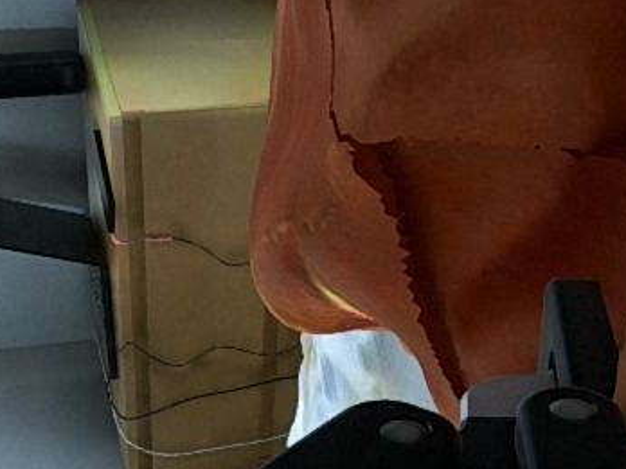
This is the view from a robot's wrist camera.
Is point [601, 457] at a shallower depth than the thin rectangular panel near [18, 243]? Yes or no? Yes
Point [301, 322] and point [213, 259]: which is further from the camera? Point [213, 259]
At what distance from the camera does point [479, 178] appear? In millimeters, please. Approximately 263 mm
